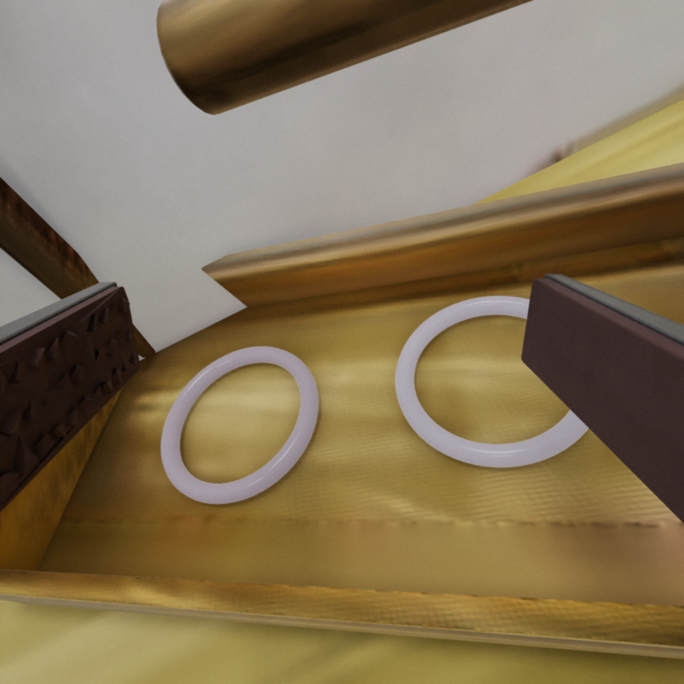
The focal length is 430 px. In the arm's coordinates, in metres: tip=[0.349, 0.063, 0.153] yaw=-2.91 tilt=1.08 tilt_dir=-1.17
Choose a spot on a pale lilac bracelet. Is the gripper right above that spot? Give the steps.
Pale lilac bracelet: at (463, 312)
Going straight down, the gripper lands at: (403, 461)
Error right in the picture ≈ 0.033 m
Error up in the picture ≈ 0.057 m
Picture right, in the arm's axes = (cos(yaw), sin(yaw)) = (cos(-2.91), sin(-2.91)) = (-0.973, -0.230)
Picture up, in the arm's axes = (-sin(yaw), cos(yaw)) = (0.230, -0.973)
Move = error right × picture right + error up × picture up = 0.033 × (-0.973, -0.230) + 0.057 × (0.230, -0.973) = (-0.019, -0.063) m
New position = tip + move = (0.349, 0.063) + (-0.019, -0.063) = (0.330, 0.000) m
Distance to move = √((-0.019)² + (-0.063)²) = 0.066 m
Lined up (within 0.02 m)? 0.066 ≥ 0.02, so no
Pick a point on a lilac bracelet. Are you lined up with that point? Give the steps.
Lilac bracelet: at (175, 475)
Going straight down, the gripper lands at: (403, 461)
Error right in the picture ≈ -0.090 m
Error up in the picture ≈ 0.005 m (measured parallel to the ground, though from here the point appears below the landing spot)
Picture right, in the arm's axes = (cos(yaw), sin(yaw)) = (cos(-2.91), sin(-2.91)) = (-0.973, -0.230)
Picture up, in the arm's axes = (-sin(yaw), cos(yaw)) = (0.230, -0.973)
Move = error right × picture right + error up × picture up = -0.090 × (-0.973, -0.230) + 0.005 × (0.230, -0.973) = (0.089, 0.016) m
New position = tip + move = (0.349, 0.063) + (0.089, 0.016) = (0.438, 0.079) m
Distance to move = √(0.089² + 0.016²) = 0.090 m
Lined up (within 0.02 m)? 0.090 ≥ 0.02, so no
